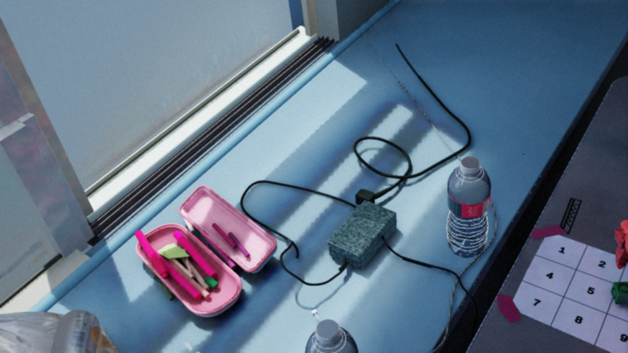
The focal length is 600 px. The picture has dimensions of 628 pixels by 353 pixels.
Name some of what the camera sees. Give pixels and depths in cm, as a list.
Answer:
- pink pen (145, 246): 105.1 cm
- white paper (584, 282): 88.8 cm
- speckled power adapter (365, 230): 101.9 cm
- green eraser (172, 249): 105.9 cm
- clear water bottle (464, 209): 91.1 cm

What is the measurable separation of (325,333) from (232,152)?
68.2 cm

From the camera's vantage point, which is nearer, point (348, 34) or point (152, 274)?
point (152, 274)

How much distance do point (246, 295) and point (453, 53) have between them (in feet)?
2.822

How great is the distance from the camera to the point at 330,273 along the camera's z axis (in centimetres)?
100.6

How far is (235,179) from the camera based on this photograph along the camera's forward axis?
122.3cm

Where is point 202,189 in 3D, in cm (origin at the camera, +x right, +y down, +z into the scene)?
(-21.3, 2.4, 113.7)

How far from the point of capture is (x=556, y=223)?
0.983 meters

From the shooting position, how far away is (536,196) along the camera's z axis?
47.43 inches

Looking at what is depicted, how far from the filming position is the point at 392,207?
111.1 centimetres

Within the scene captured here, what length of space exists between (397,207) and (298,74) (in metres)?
0.540

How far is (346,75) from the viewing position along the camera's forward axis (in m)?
1.482

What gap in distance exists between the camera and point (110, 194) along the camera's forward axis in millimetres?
1206

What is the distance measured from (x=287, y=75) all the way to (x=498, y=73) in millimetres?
514

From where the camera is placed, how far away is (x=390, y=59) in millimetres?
1519

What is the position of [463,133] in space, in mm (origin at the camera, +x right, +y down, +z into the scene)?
(315, -91, 1256)

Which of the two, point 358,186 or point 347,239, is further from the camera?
point 358,186

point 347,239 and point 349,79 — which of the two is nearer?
point 347,239
